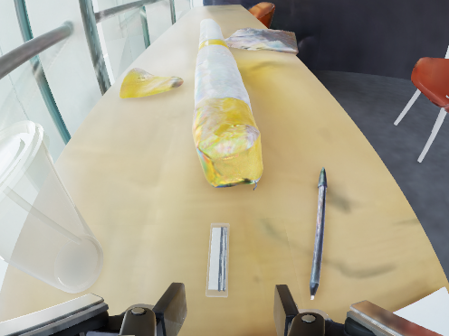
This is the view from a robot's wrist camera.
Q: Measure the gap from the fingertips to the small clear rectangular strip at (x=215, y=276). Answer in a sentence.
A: It measures 0.055 m.
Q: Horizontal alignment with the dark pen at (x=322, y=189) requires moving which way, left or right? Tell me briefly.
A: Right, that's it.
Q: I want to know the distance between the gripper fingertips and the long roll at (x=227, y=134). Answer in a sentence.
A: I'd put it at 0.134 m.
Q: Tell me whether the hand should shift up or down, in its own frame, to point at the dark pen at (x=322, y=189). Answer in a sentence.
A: It's up.
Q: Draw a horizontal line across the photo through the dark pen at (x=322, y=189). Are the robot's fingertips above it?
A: No.
